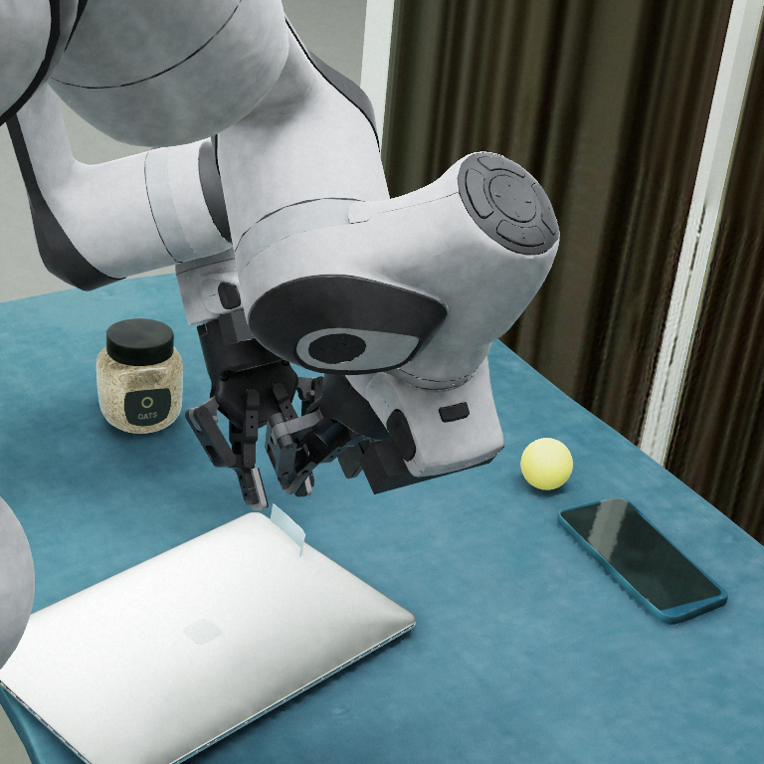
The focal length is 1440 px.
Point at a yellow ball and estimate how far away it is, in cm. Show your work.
Position in the image: (540, 473)
Edge pixels: (520, 463), (572, 463)
Apparent span = 572 - 520 = 52 px
Actual span ≈ 5.1 cm
Depth = focal length * actual span / apparent span = 1440 * 5.1 / 52 = 141.2 cm
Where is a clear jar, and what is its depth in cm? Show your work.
Position in the image: (125, 397)
Edge pixels: (97, 389), (182, 389)
Apparent span = 182 - 97 = 85 px
Actual span ≈ 8.5 cm
Depth = focal length * actual span / apparent span = 1440 * 8.5 / 85 = 144.0 cm
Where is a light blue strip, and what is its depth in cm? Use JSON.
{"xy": [298, 536], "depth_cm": 128.6}
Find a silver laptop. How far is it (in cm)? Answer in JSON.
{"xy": [209, 645], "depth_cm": 115.6}
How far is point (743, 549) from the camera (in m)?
1.362
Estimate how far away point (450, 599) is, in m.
1.257
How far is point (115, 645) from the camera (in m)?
1.148
